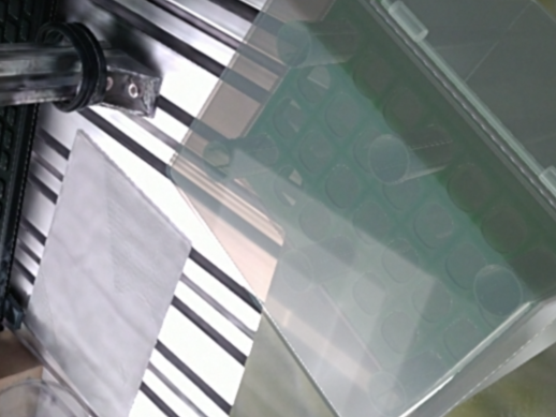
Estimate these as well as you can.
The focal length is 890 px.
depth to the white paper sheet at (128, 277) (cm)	62.0
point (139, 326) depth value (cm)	62.1
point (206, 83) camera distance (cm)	53.8
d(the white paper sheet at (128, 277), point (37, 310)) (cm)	13.0
